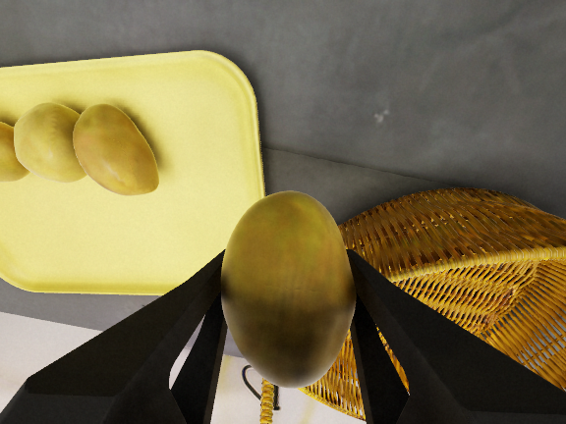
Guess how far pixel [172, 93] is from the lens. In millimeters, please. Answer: Approximately 184 mm.
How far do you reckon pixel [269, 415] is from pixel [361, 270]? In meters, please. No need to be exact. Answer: They're about 0.12 m apart.
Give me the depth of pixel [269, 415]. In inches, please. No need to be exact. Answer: I'd say 6 in.
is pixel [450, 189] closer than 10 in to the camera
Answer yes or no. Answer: Yes.
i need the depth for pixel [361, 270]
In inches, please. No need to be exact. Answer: About 4 in from the camera.
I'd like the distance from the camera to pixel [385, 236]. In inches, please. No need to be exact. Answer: Maybe 7 in.
